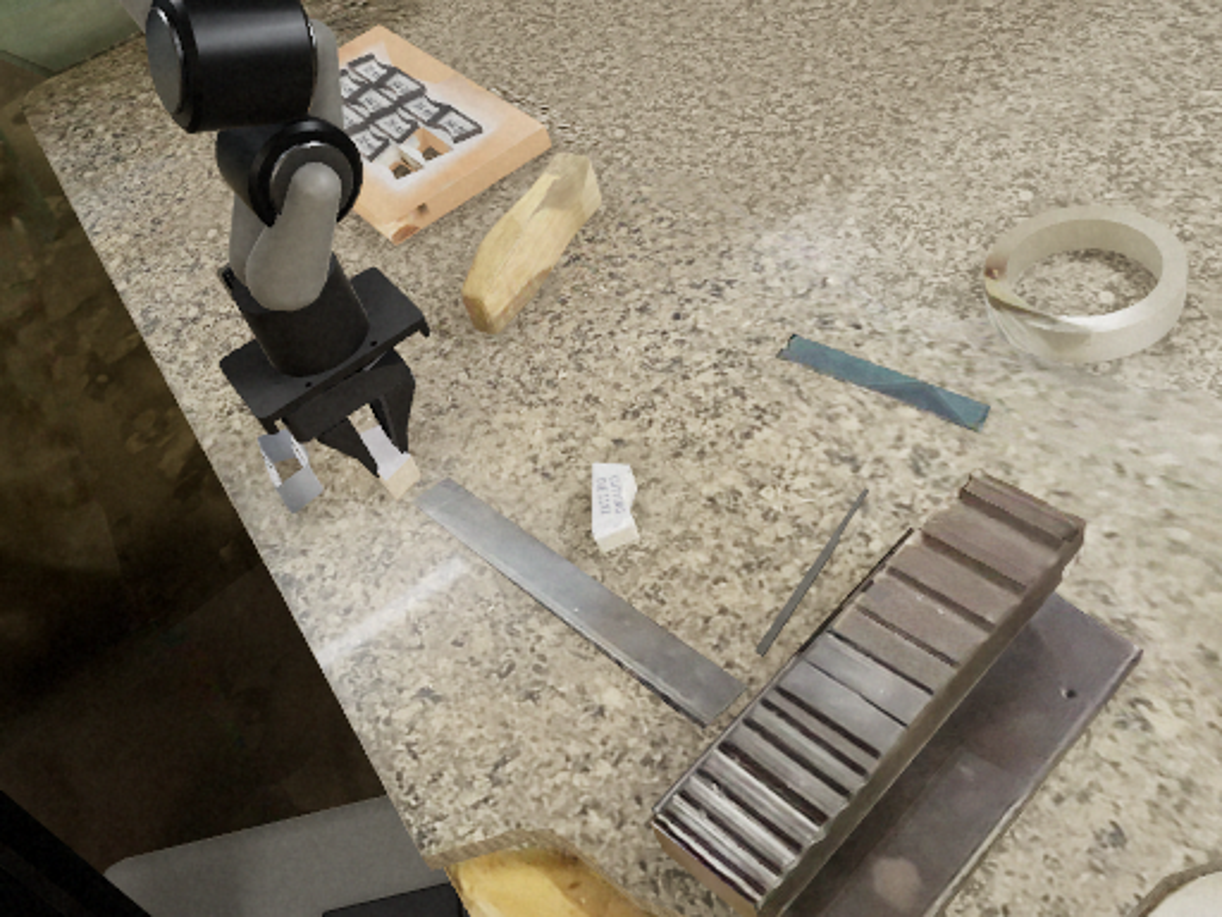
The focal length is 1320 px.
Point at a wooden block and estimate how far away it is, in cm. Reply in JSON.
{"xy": [528, 235], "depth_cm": 83.9}
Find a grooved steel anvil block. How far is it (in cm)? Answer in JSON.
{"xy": [963, 598], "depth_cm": 55.0}
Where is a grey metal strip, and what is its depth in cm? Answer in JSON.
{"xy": [452, 507], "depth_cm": 74.9}
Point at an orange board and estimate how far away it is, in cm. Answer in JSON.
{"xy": [473, 130], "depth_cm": 97.2}
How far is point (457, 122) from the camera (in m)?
0.993
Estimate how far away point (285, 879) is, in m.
1.406
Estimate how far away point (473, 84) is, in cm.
102.5
